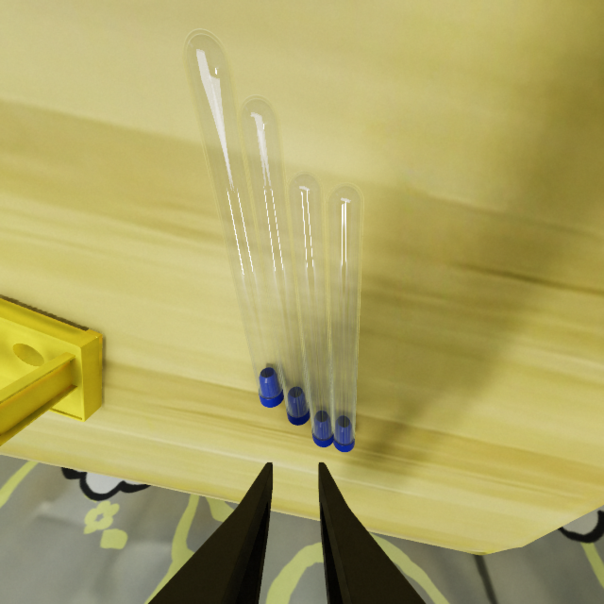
From the viewpoint of this photo, the spot at pixel (509,32) is sixty-five millimetres away.
In camera coordinates, the clear test tube at (344,208) has a depth of seventy-six millimetres.
Looking through the camera, the spot at pixel (140,108) is about eighty-one millimetres away.
Relative to the camera, the spot at pixel (285,499) sits at a depth of two hundred fourteen millimetres.
The segment joining the spot at pixel (177,95) and the clear test tube at (344,208) has a length of seventy-eight millimetres.
The spot at pixel (396,32) is at a depth of sixty-seven millimetres.
Of the spot at pixel (177,95) and the spot at pixel (410,517), the one nearer the lens is the spot at pixel (177,95).
The distance from the camera to the spot at pixel (467,269) is ninety-eight millimetres.
